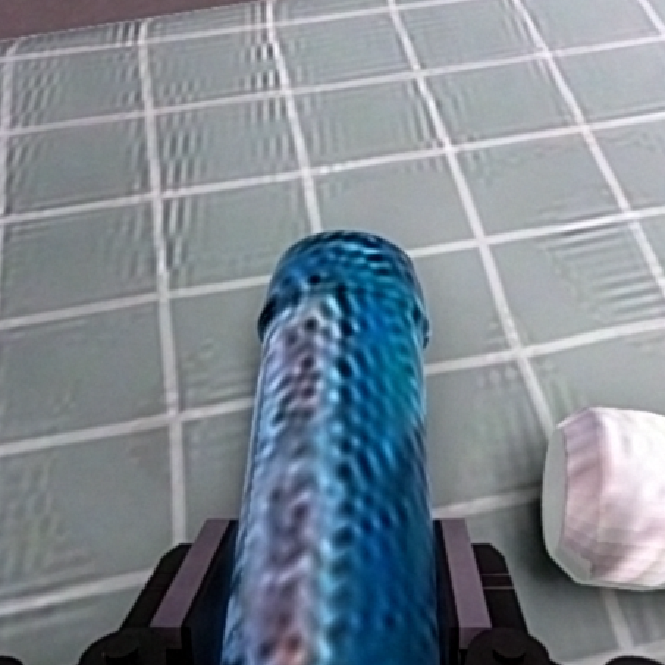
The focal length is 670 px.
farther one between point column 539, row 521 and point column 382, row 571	point column 539, row 521
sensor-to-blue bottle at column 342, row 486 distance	12.4 centimetres
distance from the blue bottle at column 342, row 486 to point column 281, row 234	10.6 centimetres
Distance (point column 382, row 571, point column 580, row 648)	6.1 centimetres
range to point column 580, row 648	14.5 centimetres
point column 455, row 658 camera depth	10.6 centimetres
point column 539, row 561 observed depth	15.5 centimetres
